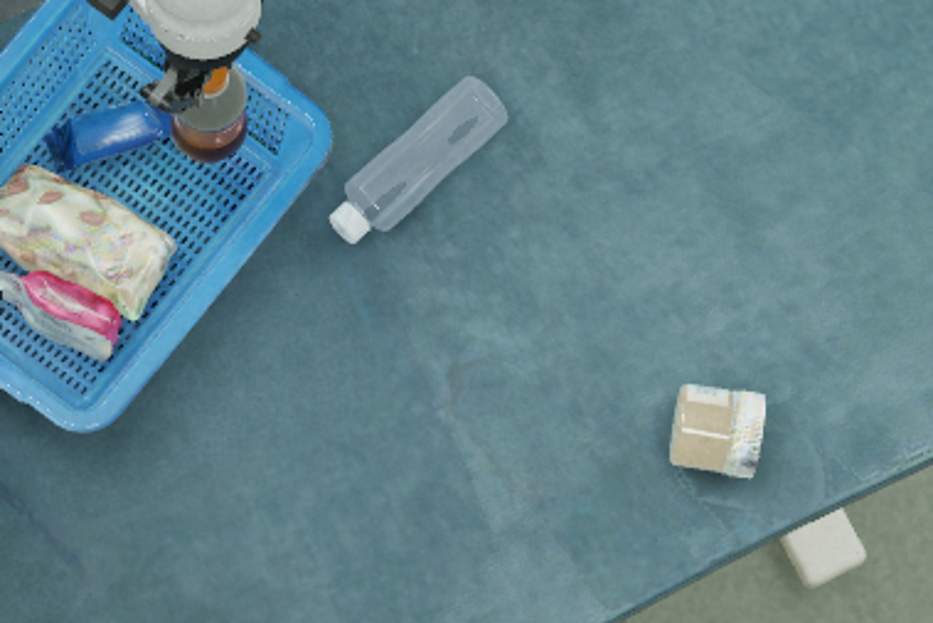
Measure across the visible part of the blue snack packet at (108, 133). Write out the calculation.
Actual size ≈ 4.1 cm
Opposite edges: (101, 108), (115, 154)
Size in pixels = √((115 - 101)² + (154 - 108)²) = 48 px
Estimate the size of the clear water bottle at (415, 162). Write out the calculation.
Actual size ≈ 15.3 cm
Opposite edges: (360, 213), (492, 93)
Size in pixels = √((492 - 360)² + (213 - 93)²) = 178 px
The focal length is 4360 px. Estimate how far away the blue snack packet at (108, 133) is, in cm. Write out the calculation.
Depth = focal length · actual size / size in pixels = 4360 · 4.1 / 48 = 372.4 cm
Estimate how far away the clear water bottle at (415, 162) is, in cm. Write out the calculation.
Depth = focal length · actual size / size in pixels = 4360 · 15.3 / 178 = 374.8 cm
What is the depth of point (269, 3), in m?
3.778
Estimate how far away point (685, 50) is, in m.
3.802
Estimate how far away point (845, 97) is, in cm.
380.3
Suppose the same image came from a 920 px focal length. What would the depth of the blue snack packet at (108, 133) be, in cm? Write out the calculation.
Depth = focal length · actual size / size in pixels = 920 · 4.1 / 48 = 78.6 cm
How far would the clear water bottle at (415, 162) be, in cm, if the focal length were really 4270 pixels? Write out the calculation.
Depth = focal length · actual size / size in pixels = 4270 · 15.3 / 178 = 367.0 cm
